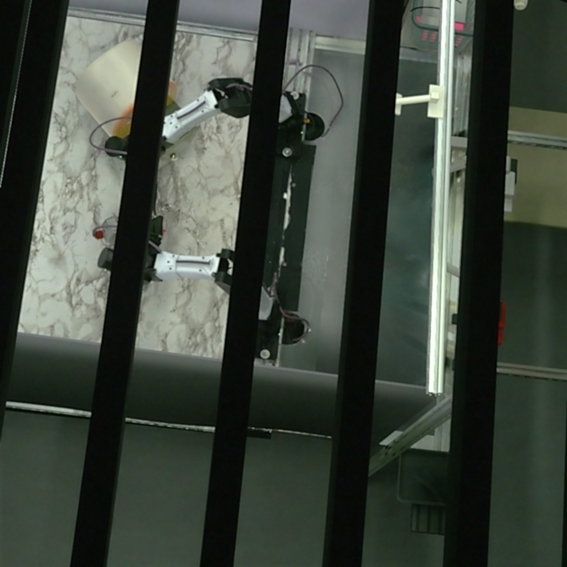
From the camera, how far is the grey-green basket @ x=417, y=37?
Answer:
Looks like 13.1 feet.
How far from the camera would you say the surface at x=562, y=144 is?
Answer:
About 13.0 feet from the camera.
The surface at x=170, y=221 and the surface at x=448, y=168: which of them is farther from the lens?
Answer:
Looks like the surface at x=170, y=221.
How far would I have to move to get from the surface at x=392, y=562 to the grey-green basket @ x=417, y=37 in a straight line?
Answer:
5.5 feet or so.
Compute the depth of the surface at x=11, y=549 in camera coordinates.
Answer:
14.0 feet, roughly.
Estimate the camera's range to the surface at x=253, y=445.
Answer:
I'd say 14.6 feet.
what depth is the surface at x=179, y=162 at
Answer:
It's 12.7 feet away.
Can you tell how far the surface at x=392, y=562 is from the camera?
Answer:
14.3 feet from the camera.
